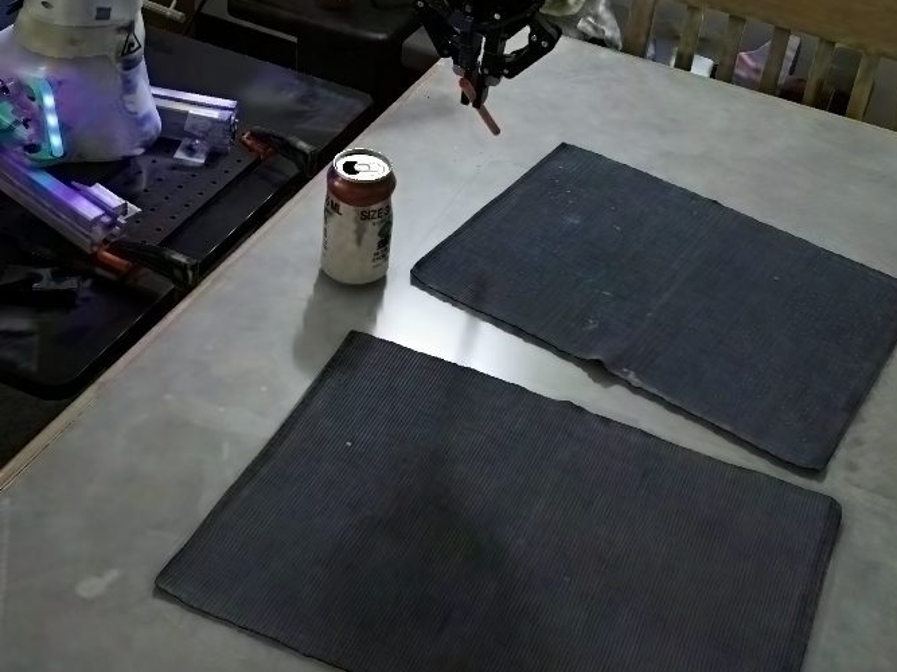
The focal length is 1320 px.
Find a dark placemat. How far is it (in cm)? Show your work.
Location: (600, 262)
Edges: (493, 199), (873, 385)
Size in the image = sqrt((873 - 493)^2 + (385 - 199)^2) = 423 px
Physical size: about 43.4 cm
Distance from the camera = focal length * physical size / size in the image = 1320 * 43.4 / 423 = 135.4 cm
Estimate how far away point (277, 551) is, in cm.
98.5
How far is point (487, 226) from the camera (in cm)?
137.2
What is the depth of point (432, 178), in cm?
144.0
